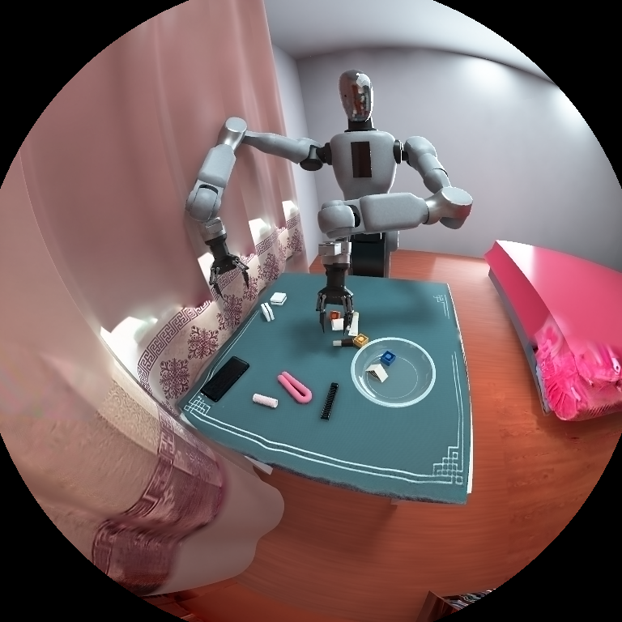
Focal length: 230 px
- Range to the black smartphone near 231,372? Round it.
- 66 cm
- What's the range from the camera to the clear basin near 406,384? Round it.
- 56 cm
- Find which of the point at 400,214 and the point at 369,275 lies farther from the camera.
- The point at 369,275
